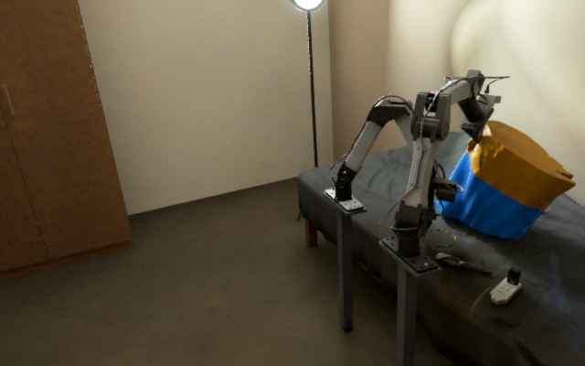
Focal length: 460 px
Pixel (514, 329) lies at roughly 4.1 ft from the camera.
Of the white power strip located at (498, 294) and pixel (237, 56), the camera is farther from pixel (237, 56).
Between pixel (568, 327) and pixel (568, 188), the object deeper in the scene is pixel (568, 188).
